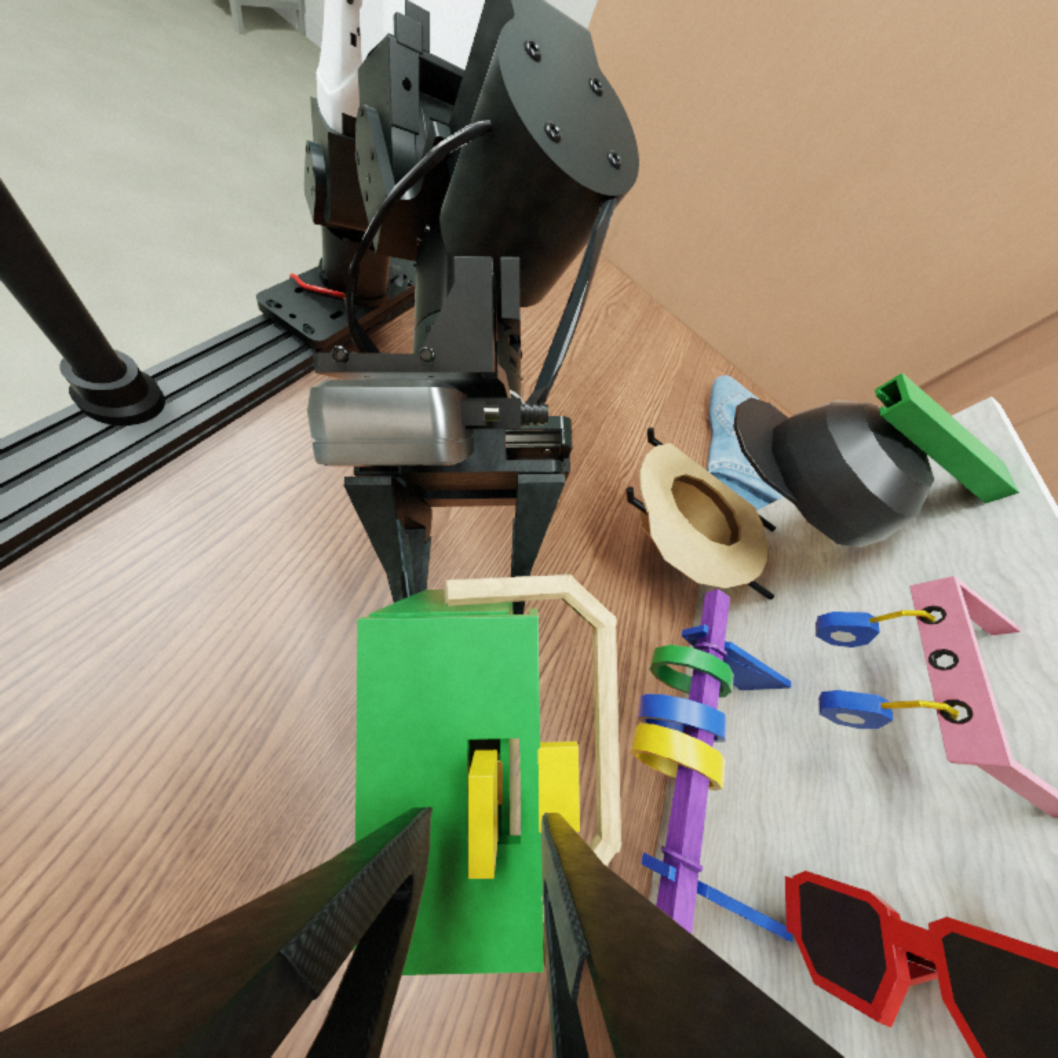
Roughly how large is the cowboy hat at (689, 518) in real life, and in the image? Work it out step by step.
True span ≈ 15.8 cm
Edge pixels: (639, 480), (761, 572)
Span in pixels = √((761 − 639)² + (572 − 480)²) = 153 px
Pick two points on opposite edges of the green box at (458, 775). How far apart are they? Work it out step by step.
True span ≈ 9.9 cm
Edge pixels: (355, 778), (619, 771)
Span in pixels = √((619 − 355)² + (778 − 771)²) = 264 px
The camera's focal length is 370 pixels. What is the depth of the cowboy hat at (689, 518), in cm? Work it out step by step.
Distance = focal length × true span / span in pixels = 370 × 15.8 / 153 = 38.2 cm
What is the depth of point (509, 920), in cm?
11.4
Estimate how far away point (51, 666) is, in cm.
22.6
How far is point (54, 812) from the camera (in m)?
0.20
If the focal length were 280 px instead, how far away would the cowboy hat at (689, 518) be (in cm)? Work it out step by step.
Distance = focal length × true span / span in pixels = 280 × 15.8 / 153 = 28.9 cm
